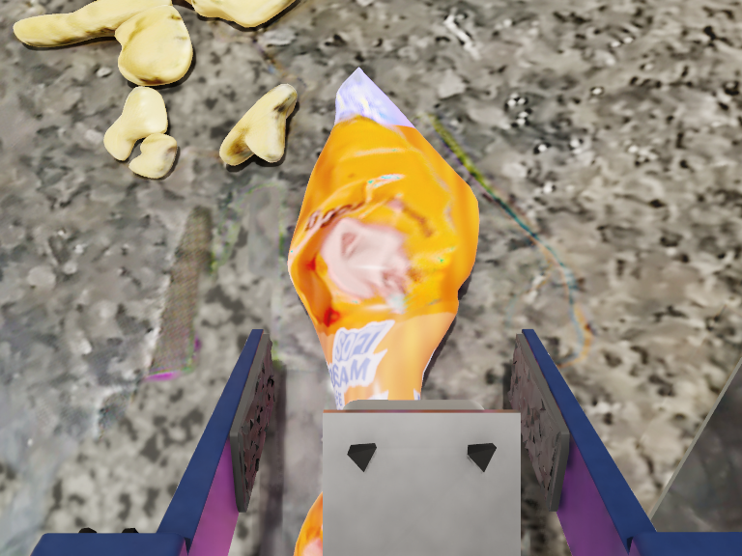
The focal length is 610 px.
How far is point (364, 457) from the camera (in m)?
0.081
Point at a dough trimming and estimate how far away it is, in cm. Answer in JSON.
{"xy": [144, 59], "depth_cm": 24.9}
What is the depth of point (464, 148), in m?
0.249
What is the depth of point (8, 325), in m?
0.230
